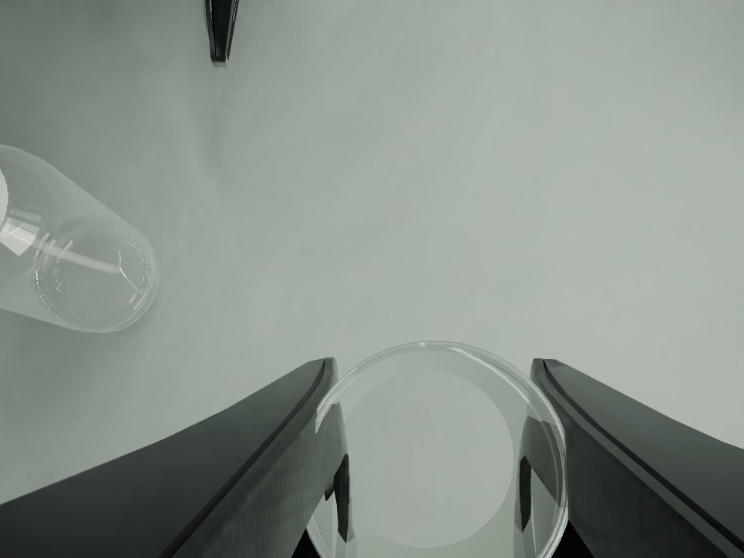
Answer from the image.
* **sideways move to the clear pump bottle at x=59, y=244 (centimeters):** left: 7.2
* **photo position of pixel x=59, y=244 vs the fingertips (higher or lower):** higher
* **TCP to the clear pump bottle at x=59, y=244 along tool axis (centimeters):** 6.9
